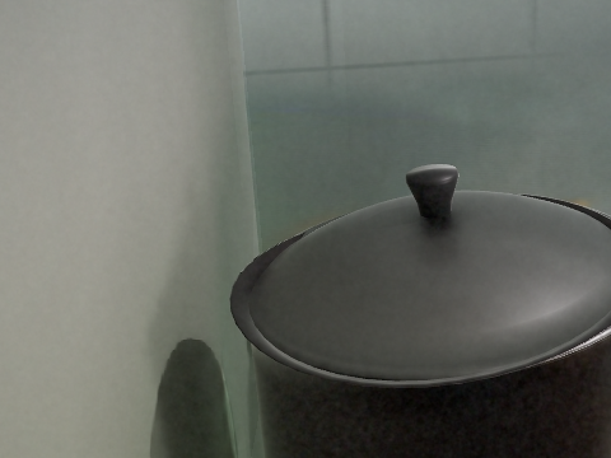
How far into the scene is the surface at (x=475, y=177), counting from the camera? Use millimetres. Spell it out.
Eight hundred twenty-five millimetres.

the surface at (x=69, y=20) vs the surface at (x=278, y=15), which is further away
The surface at (x=278, y=15).

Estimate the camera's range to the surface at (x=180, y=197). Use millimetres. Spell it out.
Four hundred ninety-one millimetres.

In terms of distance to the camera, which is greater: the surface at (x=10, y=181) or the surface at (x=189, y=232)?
The surface at (x=189, y=232).

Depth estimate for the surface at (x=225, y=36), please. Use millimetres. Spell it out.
Six hundred ninety-seven millimetres.

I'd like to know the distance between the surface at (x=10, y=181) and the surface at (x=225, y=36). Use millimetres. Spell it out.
Four hundred seventy millimetres.

